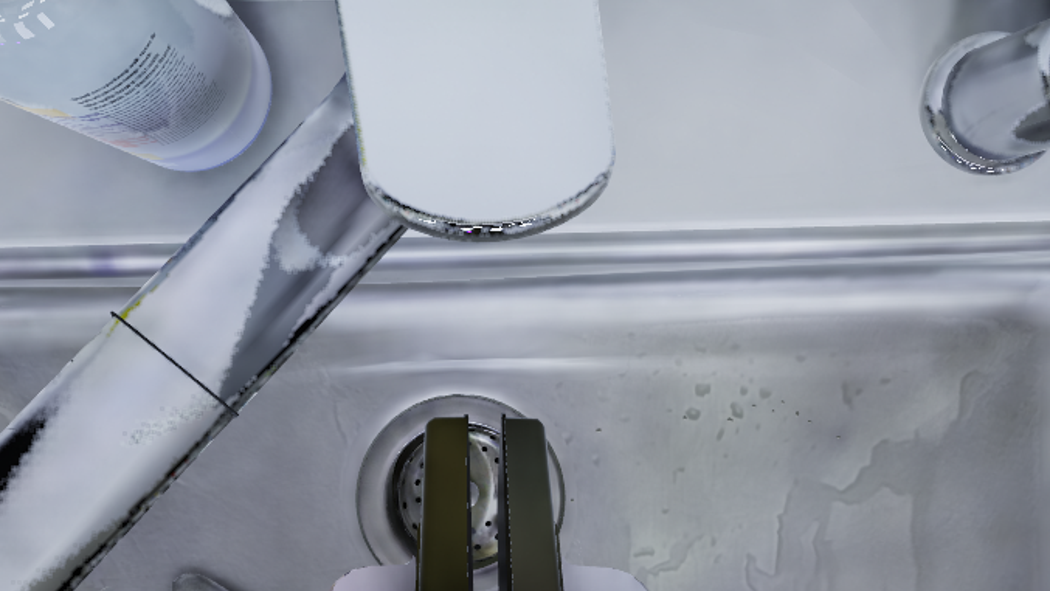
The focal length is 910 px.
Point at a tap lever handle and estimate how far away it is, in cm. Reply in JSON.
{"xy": [470, 132], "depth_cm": 13.6}
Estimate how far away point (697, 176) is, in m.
0.359
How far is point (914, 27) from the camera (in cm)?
35.8
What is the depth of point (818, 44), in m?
0.358
